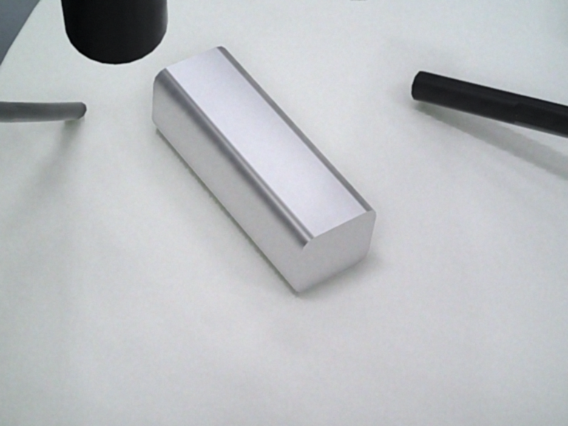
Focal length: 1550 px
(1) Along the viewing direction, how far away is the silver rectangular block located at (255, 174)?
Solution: 39.9 centimetres
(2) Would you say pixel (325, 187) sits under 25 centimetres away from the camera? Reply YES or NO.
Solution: NO
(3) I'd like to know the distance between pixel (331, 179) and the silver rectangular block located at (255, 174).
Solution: 2.0 centimetres
